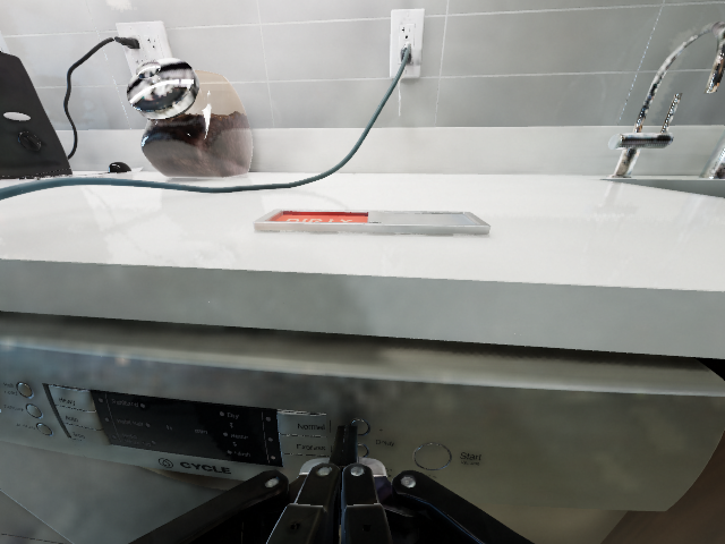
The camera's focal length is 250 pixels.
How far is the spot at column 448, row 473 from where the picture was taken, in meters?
around 0.149 meters
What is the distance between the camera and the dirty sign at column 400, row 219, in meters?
around 0.205 meters
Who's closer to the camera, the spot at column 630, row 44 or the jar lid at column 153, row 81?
the jar lid at column 153, row 81
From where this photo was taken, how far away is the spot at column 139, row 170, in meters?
around 0.691 meters
